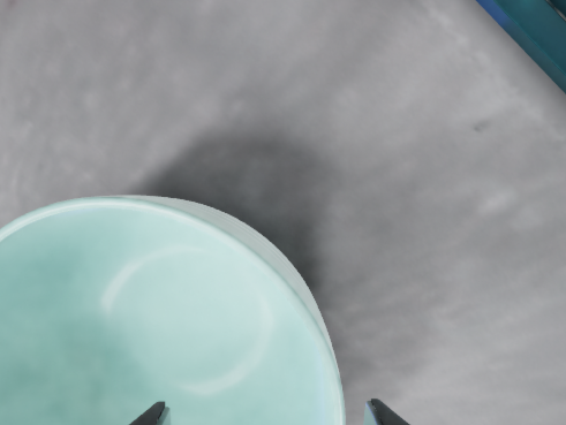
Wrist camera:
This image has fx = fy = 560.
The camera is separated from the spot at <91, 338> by 21.0 cm.
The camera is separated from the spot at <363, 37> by 17.9 cm.
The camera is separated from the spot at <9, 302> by 18.1 cm.
